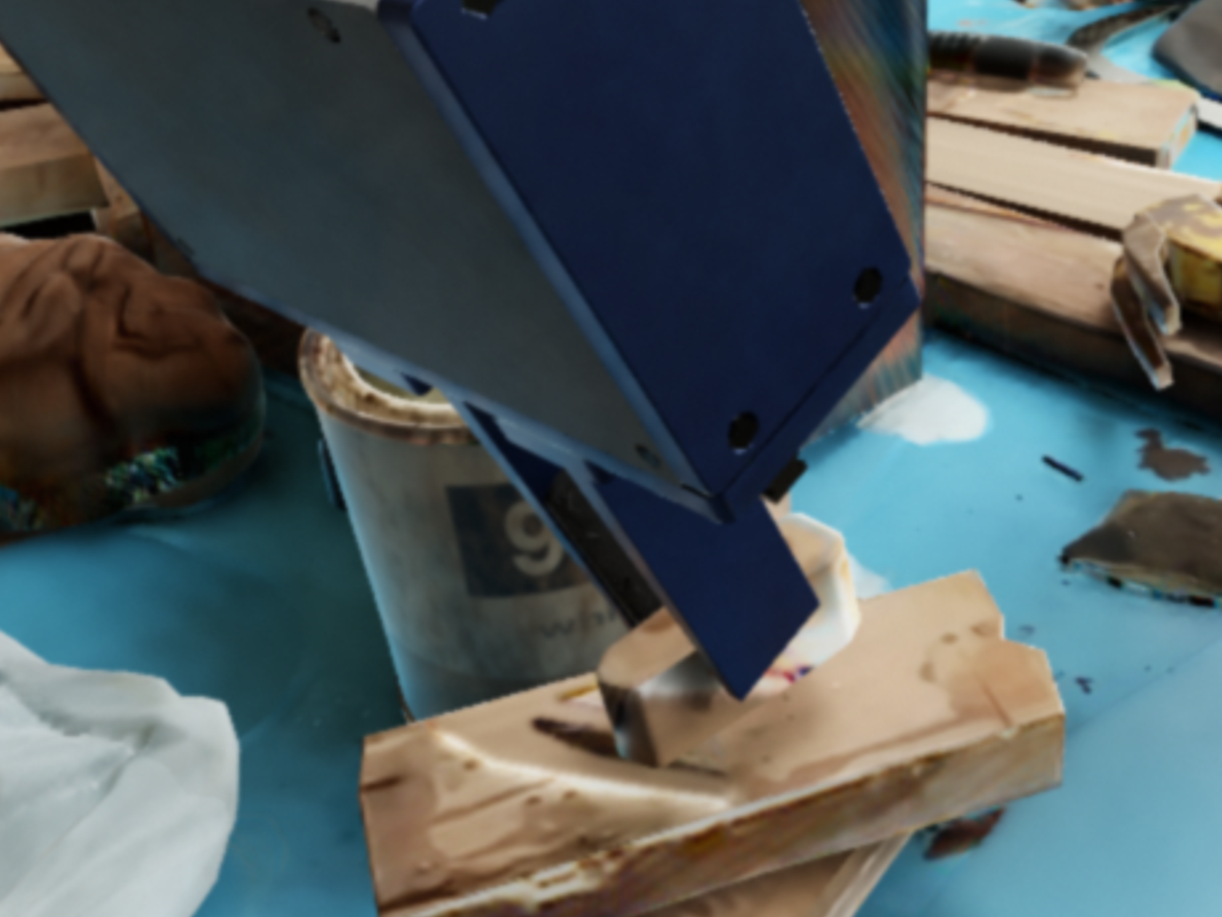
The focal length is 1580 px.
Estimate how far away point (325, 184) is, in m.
0.21
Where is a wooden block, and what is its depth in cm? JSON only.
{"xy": [500, 841], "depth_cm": 33.7}
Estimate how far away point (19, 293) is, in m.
0.54
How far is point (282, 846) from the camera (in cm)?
44.4
